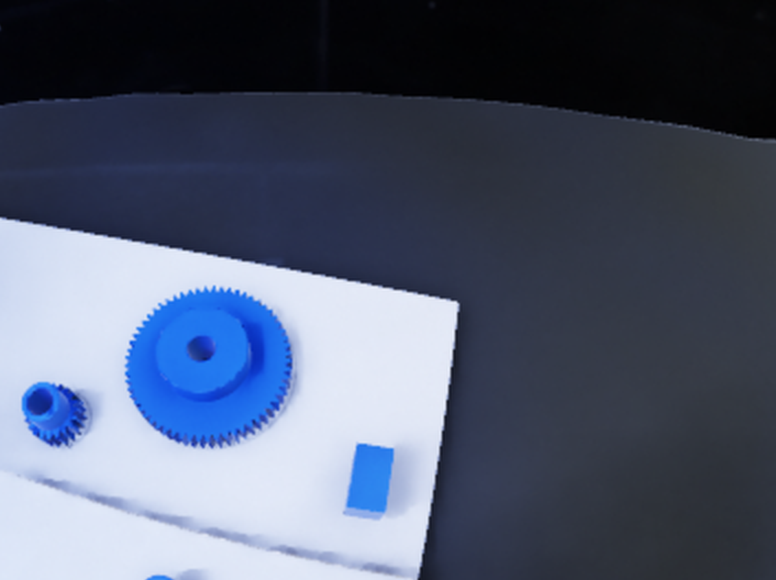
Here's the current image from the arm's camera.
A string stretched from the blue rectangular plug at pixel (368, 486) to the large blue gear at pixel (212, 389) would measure 6.2 cm.
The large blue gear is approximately 6.2 cm in width.
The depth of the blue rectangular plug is 17.6 cm.
